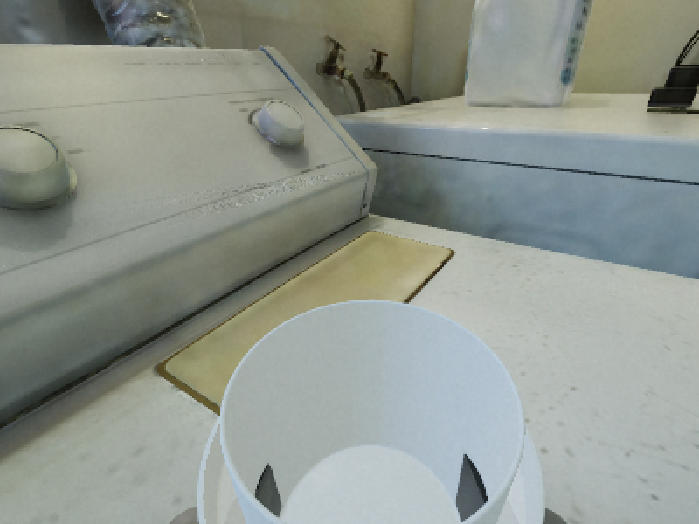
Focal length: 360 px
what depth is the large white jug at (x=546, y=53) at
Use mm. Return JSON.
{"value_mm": 556}
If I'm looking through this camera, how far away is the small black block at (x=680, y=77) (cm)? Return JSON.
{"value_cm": 53.5}
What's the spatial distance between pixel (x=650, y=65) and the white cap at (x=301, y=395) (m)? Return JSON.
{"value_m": 1.170}
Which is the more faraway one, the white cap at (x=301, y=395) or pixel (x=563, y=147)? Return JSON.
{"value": "pixel (x=563, y=147)"}
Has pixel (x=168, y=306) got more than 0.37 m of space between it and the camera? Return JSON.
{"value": false}
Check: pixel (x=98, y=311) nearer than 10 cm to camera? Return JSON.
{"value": false}
